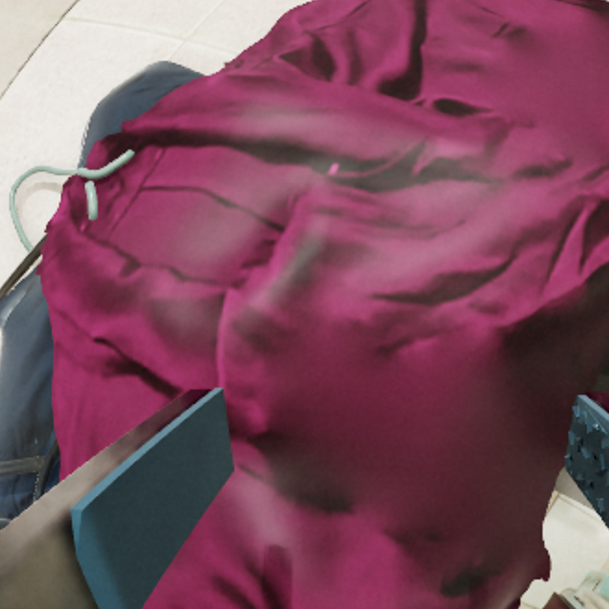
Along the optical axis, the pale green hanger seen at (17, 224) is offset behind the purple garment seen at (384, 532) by 10 centimeters.
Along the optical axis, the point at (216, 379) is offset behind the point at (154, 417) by 11 centimeters.
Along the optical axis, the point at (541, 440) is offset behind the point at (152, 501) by 15 centimeters.
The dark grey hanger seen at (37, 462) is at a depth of 20 centimeters.
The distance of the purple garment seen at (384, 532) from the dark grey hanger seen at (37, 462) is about 19 centimeters.
